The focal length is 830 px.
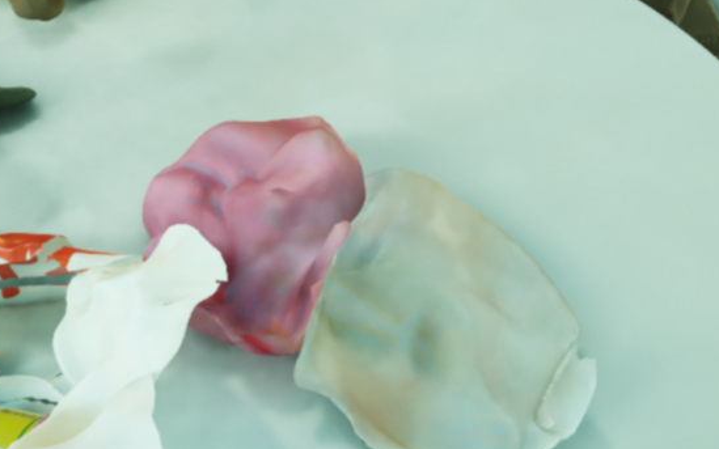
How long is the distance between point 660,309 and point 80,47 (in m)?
0.545

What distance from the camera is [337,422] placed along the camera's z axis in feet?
1.688

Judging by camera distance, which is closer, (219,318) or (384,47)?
(219,318)

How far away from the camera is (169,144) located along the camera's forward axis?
2.208 ft

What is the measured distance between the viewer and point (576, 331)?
0.521 m

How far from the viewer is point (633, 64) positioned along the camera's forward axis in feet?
2.511

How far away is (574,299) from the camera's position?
23.03 inches

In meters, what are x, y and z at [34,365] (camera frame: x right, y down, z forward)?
(-0.208, 0.090, 0.524)

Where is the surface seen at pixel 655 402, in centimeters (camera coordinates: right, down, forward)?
(18.8, 11.3, 53.3)

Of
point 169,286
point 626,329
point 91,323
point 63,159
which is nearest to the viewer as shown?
point 169,286

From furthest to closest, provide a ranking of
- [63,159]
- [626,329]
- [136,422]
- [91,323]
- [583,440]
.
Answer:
[63,159] → [626,329] → [583,440] → [91,323] → [136,422]

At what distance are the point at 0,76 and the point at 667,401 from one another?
600 mm

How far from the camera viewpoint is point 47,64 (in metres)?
0.736

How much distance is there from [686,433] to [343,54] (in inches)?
17.06

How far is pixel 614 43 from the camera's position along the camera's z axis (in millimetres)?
786

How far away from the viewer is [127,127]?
2.247ft

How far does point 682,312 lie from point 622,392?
0.085 meters

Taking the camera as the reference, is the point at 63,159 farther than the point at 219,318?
Yes

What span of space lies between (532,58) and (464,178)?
0.578ft

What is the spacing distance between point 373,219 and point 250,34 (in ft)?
1.035

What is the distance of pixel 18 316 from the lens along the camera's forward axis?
0.553 meters

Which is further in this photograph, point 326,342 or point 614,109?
point 614,109

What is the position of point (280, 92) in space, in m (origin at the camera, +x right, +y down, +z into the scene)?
(-0.069, -0.116, 0.722)
